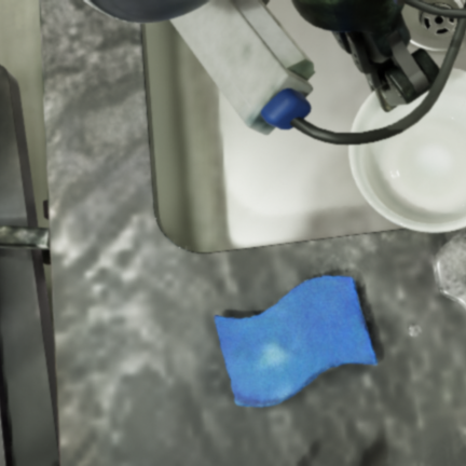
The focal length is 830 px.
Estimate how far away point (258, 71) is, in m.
0.403
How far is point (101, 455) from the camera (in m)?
0.628
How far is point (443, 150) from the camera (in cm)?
61.2
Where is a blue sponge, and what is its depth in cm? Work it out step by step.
Pixel: (341, 336)
Endpoints: (226, 367), (363, 314)
Size in pixels = √((363 − 226)² + (367 − 314)²) = 147 px
Real size ≈ 10.9 cm
Distance from the camera = focal length × real size / size in pixels = 830 × 10.9 / 147 = 61.5 cm
